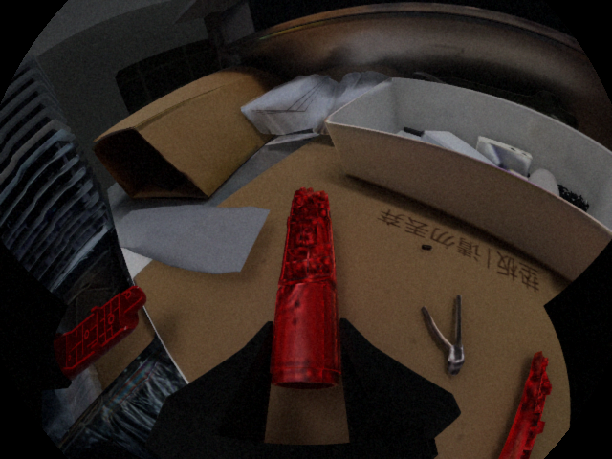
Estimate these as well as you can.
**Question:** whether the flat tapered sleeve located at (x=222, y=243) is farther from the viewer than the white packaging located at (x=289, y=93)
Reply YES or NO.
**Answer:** NO

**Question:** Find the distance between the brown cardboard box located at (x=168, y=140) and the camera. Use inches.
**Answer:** 11.1in

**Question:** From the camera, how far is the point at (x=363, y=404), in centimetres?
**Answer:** 7.9cm

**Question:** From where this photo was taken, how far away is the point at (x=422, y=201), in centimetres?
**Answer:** 21.5cm

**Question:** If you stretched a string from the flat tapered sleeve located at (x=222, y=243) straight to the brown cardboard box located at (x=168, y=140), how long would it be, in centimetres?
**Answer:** 22.0cm

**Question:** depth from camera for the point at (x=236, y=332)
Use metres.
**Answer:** 0.156m

